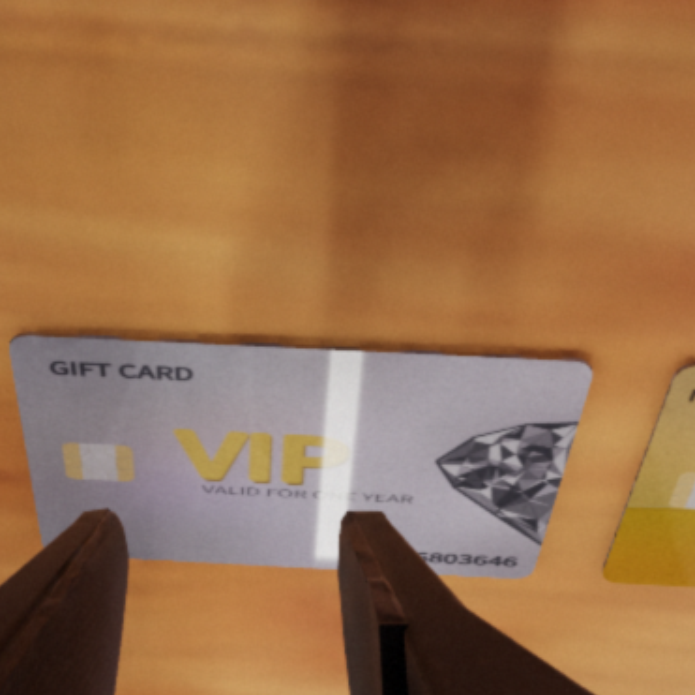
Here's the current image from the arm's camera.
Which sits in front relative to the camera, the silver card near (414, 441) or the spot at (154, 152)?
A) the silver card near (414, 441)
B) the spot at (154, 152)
B
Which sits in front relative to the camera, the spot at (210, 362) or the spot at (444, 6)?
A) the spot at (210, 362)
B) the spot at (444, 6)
B
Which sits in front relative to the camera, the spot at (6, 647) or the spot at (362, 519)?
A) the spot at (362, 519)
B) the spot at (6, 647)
B
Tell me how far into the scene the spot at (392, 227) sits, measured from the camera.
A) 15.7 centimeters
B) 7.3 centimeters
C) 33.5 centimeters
A
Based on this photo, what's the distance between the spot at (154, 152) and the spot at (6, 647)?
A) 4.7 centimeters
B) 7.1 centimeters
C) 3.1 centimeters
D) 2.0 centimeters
B
